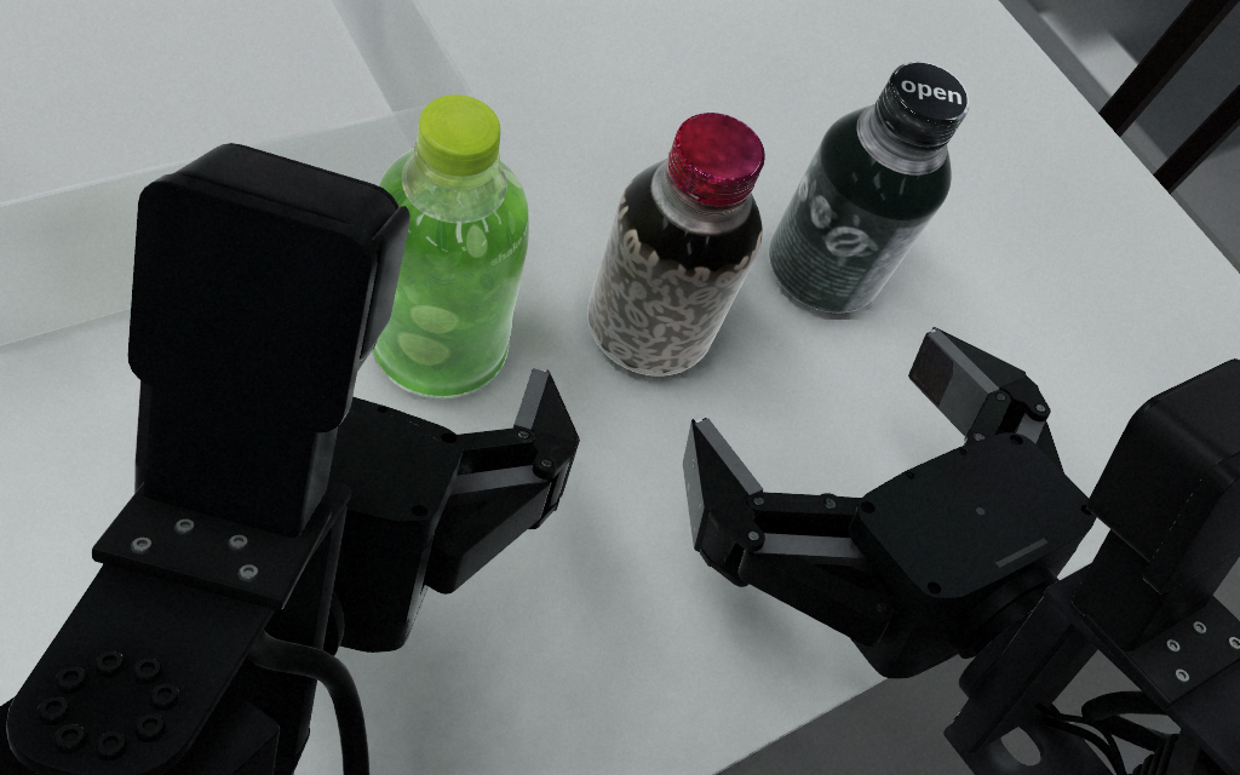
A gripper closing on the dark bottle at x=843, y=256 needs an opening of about 64 mm.
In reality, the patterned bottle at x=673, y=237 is 62 mm wide.
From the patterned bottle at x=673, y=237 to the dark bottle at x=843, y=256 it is 118 mm.
